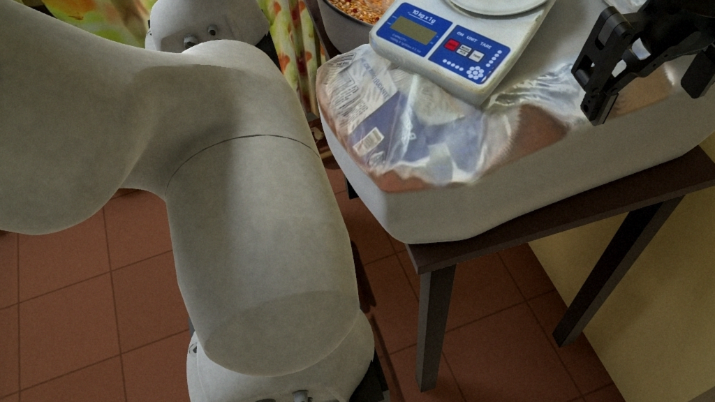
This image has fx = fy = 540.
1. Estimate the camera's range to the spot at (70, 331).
Roughly 1.52 metres.
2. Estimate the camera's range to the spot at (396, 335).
Roughly 1.45 metres.
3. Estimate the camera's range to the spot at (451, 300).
Roughly 1.49 metres.
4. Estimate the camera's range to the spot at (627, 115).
Roughly 0.63 metres.
